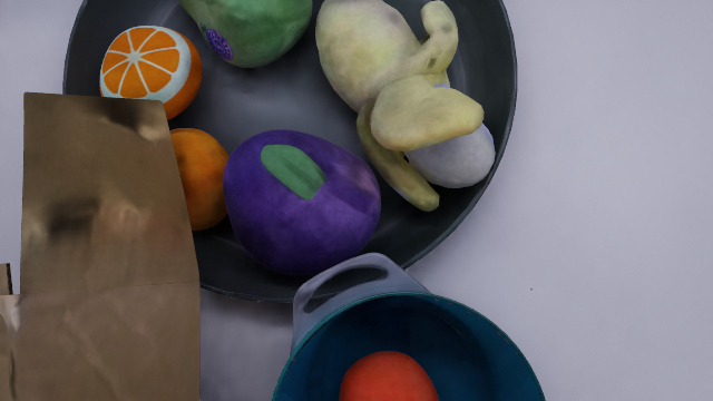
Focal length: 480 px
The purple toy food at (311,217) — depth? Maybe 21.6 cm.
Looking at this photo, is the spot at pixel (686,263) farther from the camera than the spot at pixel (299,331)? yep
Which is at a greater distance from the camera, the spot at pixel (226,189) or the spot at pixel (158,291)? The spot at pixel (226,189) is further.
